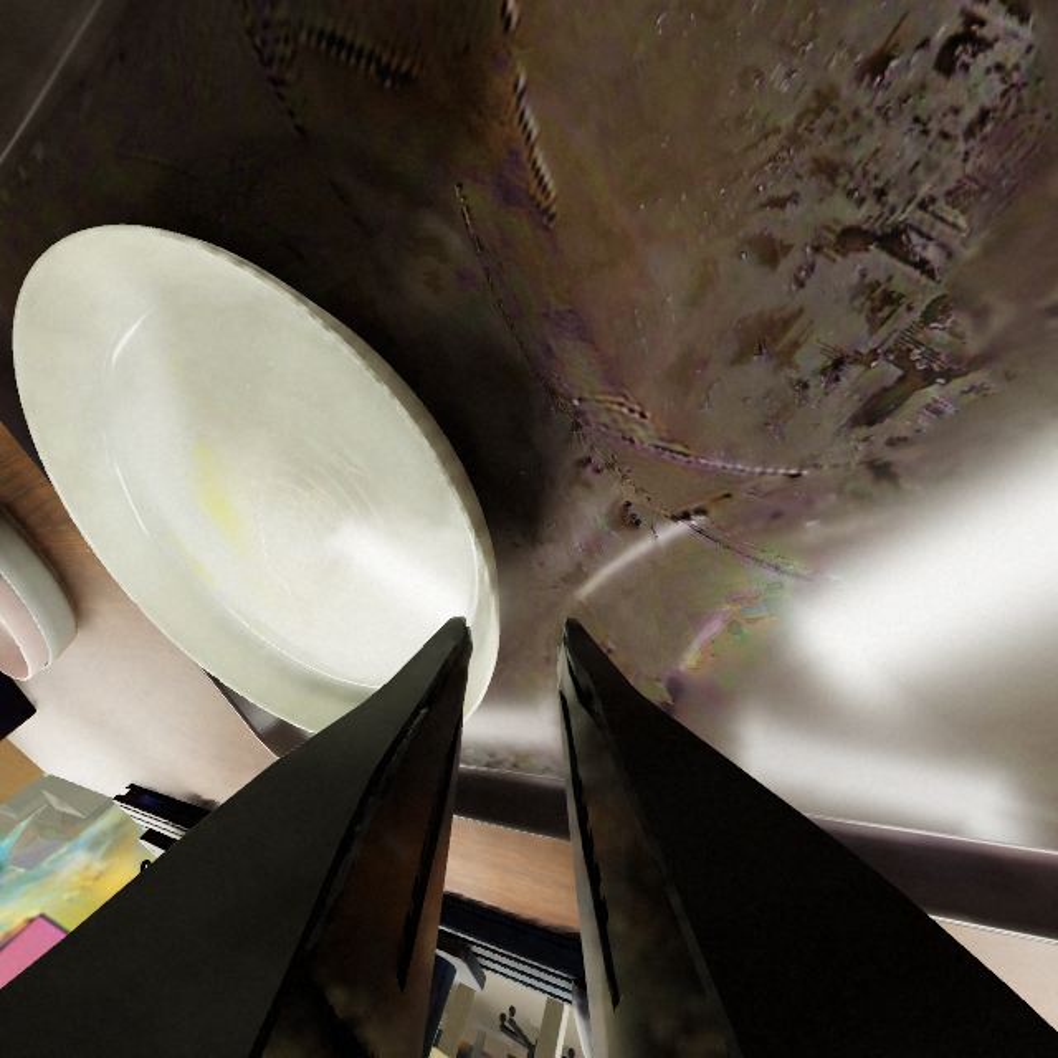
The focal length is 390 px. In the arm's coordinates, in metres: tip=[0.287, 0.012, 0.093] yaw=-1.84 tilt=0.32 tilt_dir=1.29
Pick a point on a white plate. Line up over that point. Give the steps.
White plate: pixel (245, 518)
Where the gripper would land: (547, 573)
Error right in the picture ≈ -0.122 m
Error up in the picture ≈ 0.001 m
Picture right, in the arm's axes = (cos(yaw), sin(yaw)) = (cos(-1.84), sin(-1.84)) = (-0.266, -0.964)
Picture up, in the arm's axes = (-sin(yaw), cos(yaw)) = (0.964, -0.266)
Move = error right × picture right + error up × picture up = -0.122 × (-0.266, -0.964) + 0.001 × (0.964, -0.266) = (0.033, 0.117) m
New position = tip + move = (0.287, 0.012) + (0.033, 0.117) = (0.320, 0.129) m
Distance to move = √(0.033² + 0.117²) = 0.122 m
Already lined up (within 0.02 m)? 0.122 ≥ 0.02, so no
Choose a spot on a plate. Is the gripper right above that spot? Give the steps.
Plate: pixel (50, 592)
Where the gripper would land: (547, 573)
Error right in the picture ≈ -0.311 m
Error up in the picture ≈ -0.082 m
Picture right, in the arm's axes = (cos(yaw), sin(yaw)) = (cos(-1.84), sin(-1.84)) = (-0.266, -0.964)
Picture up, in the arm's axes = (-sin(yaw), cos(yaw)) = (0.964, -0.266)
Move = error right × picture right + error up × picture up = -0.311 × (-0.266, -0.964) + (-0.082) × (0.964, -0.266) = (0.004, 0.322) m
New position = tip + move = (0.287, 0.012) + (0.004, 0.322) = (0.291, 0.334) m
Distance to move = √(0.004² + 0.322²) = 0.322 m
Lined up (within 0.02 m)? 0.322 ≥ 0.02, so no
